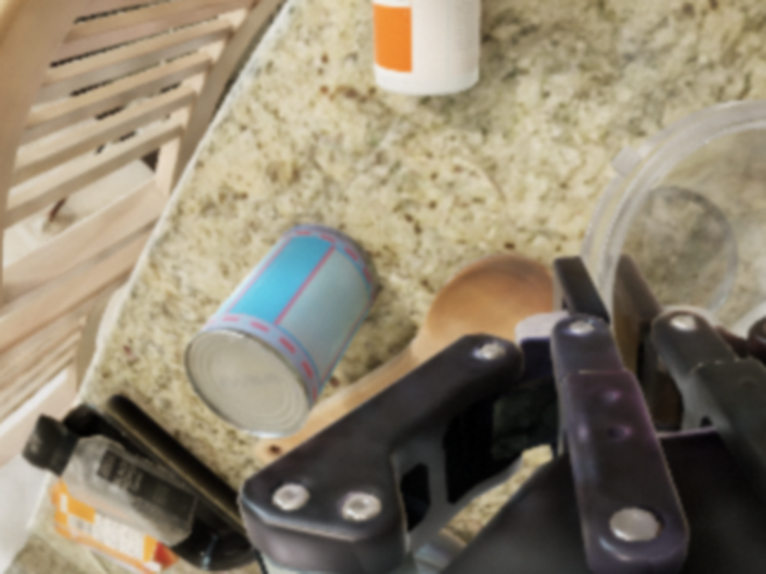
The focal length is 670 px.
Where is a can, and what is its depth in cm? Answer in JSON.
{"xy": [317, 285], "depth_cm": 35.8}
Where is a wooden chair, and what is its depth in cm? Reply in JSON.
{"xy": [25, 32], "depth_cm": 31.7}
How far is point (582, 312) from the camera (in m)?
0.14
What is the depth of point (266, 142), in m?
0.38
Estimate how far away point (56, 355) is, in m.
0.87
